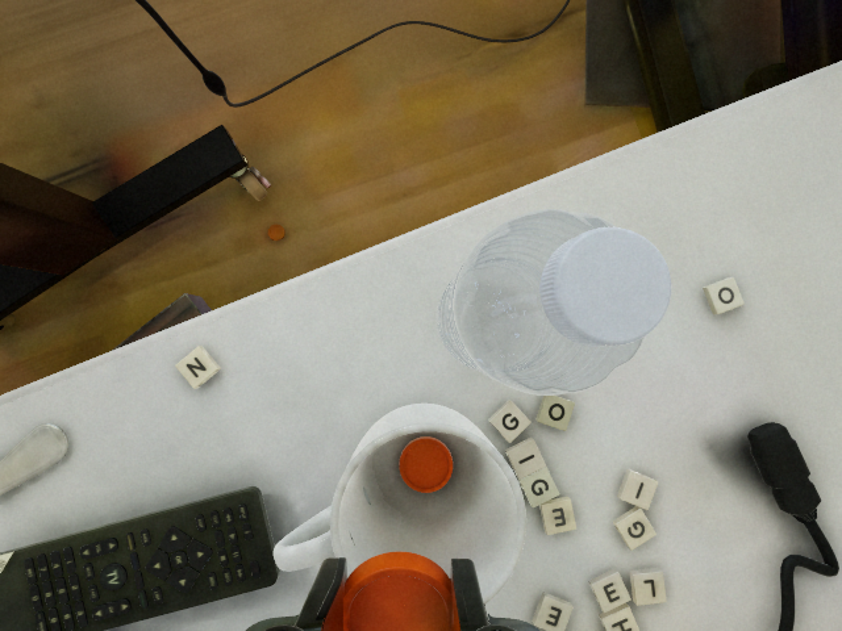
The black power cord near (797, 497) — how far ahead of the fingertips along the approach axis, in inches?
5.8

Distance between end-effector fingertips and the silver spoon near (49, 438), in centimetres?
26.7

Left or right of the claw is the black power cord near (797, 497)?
right

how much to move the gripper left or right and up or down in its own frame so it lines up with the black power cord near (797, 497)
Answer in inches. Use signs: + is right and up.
[9.1, -0.7]

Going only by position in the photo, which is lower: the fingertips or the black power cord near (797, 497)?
the fingertips

